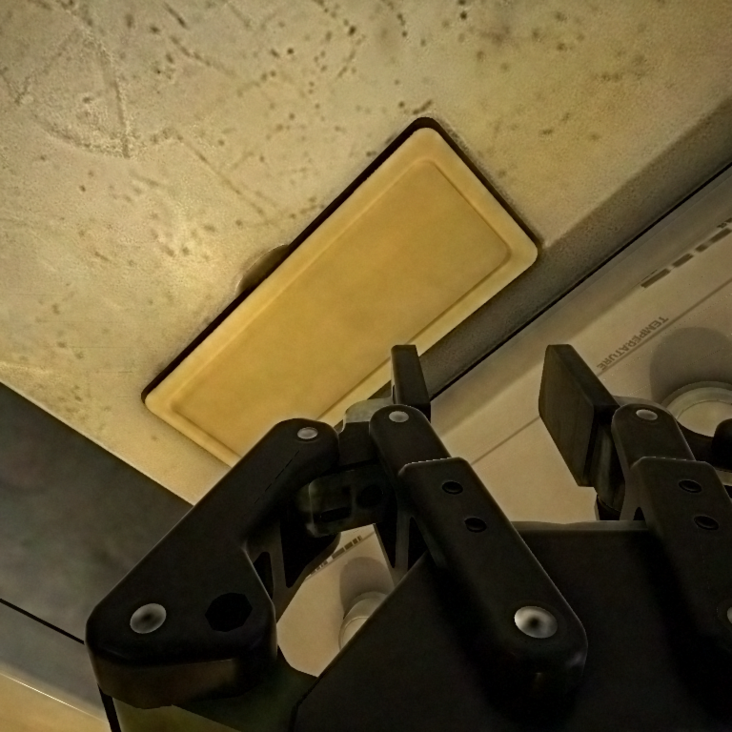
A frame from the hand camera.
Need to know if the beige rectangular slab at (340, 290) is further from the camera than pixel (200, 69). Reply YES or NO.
YES
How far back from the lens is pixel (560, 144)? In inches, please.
11.2
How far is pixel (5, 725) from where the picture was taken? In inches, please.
14.9
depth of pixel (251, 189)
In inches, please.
11.5
